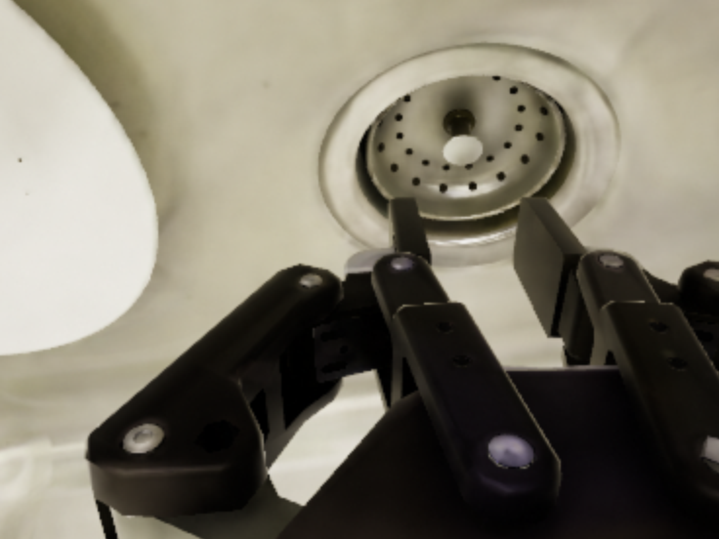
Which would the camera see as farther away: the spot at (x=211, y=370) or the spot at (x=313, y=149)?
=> The spot at (x=313, y=149)
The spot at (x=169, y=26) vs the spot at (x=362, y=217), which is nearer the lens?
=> The spot at (x=169, y=26)
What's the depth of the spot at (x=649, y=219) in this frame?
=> 260 mm
